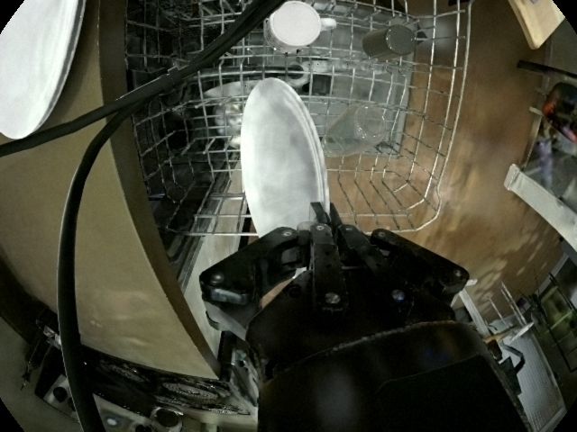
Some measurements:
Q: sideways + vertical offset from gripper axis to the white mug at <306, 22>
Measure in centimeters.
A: 1.1 cm to the right, 21.9 cm up
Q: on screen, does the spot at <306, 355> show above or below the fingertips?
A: below
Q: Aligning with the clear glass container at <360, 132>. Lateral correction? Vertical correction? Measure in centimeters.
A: 8.5 cm to the right, 4.2 cm up
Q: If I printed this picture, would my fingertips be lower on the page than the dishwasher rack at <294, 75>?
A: yes
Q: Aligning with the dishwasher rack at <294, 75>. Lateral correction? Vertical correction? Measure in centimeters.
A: 0.3 cm to the left, 14.0 cm up
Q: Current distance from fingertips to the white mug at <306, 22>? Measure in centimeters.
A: 31.4 cm
